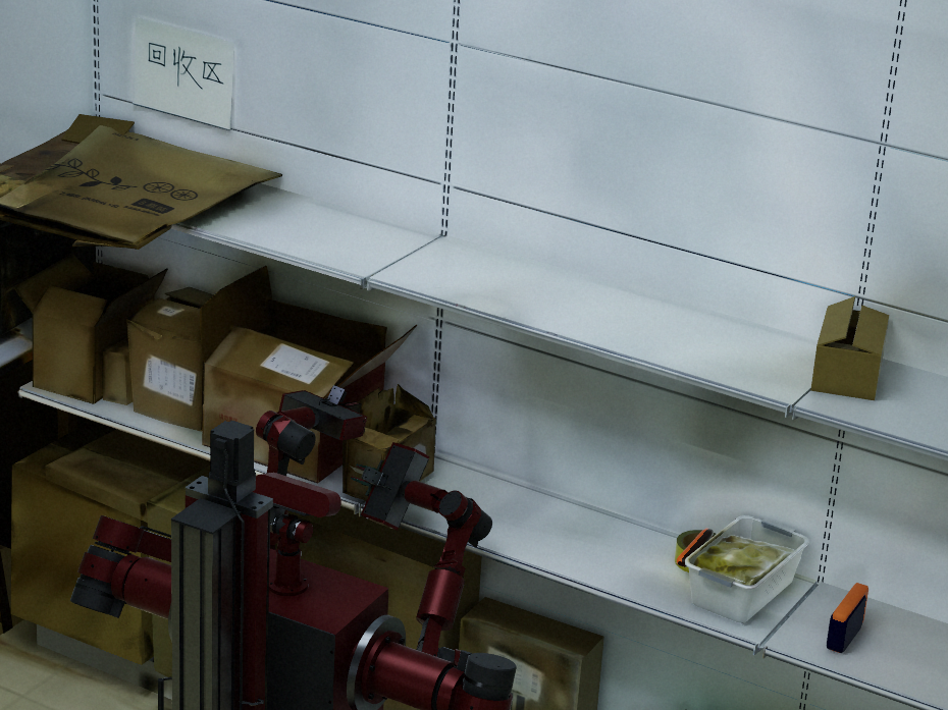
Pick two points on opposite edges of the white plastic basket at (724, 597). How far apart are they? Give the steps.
Real size ≈ 16.6 cm
Edge pixels: (716, 534), (773, 598)
Size in pixels = √((773 − 716)² + (598 − 534)²) = 86 px
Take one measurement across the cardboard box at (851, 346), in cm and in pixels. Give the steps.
Real size ≈ 11.8 cm
Edge pixels: (817, 341), (883, 351)
Size in pixels = √((883 − 817)² + (351 − 341)²) = 67 px
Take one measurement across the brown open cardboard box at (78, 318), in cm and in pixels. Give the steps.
Real size ≈ 32.6 cm
Edge pixels: (57, 394), (95, 261)
Size in pixels = √((95 − 57)² + (394 − 261)²) = 138 px
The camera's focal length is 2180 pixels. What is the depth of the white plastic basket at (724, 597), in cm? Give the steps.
Depth = focal length × real size ÷ size in pixels = 2180 × 16.6 ÷ 86 = 420.8 cm
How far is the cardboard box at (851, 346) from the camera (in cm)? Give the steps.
Depth = focal length × real size ÷ size in pixels = 2180 × 11.8 ÷ 67 = 383.9 cm
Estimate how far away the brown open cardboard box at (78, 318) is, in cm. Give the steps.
Depth = focal length × real size ÷ size in pixels = 2180 × 32.6 ÷ 138 = 515.0 cm
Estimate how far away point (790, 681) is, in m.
4.42
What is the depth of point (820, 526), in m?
4.26
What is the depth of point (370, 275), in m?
4.26
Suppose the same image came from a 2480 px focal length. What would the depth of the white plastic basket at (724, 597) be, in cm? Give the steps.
Depth = focal length × real size ÷ size in pixels = 2480 × 16.6 ÷ 86 = 478.7 cm
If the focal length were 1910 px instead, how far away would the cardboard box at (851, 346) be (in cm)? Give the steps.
Depth = focal length × real size ÷ size in pixels = 1910 × 11.8 ÷ 67 = 336.4 cm
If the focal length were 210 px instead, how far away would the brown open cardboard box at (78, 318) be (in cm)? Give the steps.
Depth = focal length × real size ÷ size in pixels = 210 × 32.6 ÷ 138 = 49.6 cm
